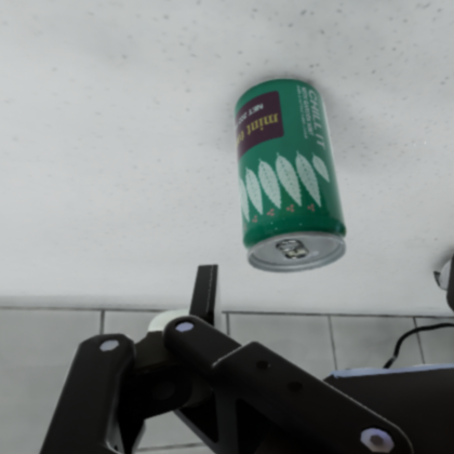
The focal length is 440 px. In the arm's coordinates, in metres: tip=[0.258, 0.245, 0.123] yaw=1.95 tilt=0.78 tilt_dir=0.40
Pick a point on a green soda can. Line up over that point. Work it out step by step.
Green soda can: at (272, 154)
Spot straight below the gripper: (291, 28)
Error right in the image: about -0.014 m
Error up in the image: about -0.031 m
Image right, in the arm's axes = (cos(yaw), sin(yaw)) = (cos(1.95), sin(1.95)) = (-0.370, 0.929)
Image up, in the arm's axes = (-sin(yaw), cos(yaw)) = (-0.929, -0.370)
Move = error right * image right + error up * image up = -0.014 * (-0.370, 0.929) + (-0.031) * (-0.929, -0.370) = (0.034, -0.002) m
New position = tip + move = (0.258, 0.245) + (0.034, -0.002) = (0.292, 0.243) m
Length of the move = sqrt(0.034^2 + (-0.002)^2) = 0.034 m
Lined up before the move (within 0.02 m)? 0.034 >= 0.02, so no
